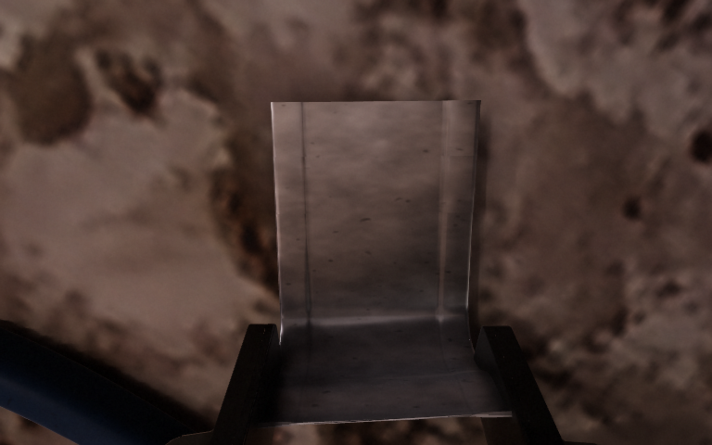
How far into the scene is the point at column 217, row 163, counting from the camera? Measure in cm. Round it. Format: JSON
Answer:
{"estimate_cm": 11}
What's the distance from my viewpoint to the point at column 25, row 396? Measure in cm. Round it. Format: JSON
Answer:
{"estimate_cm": 10}
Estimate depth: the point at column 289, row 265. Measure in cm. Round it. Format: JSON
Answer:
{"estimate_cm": 10}
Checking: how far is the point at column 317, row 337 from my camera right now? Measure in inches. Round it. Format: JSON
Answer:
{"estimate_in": 4}
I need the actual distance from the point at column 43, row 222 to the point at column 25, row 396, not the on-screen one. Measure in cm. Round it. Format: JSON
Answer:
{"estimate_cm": 5}
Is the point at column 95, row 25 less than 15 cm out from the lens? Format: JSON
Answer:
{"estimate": true}
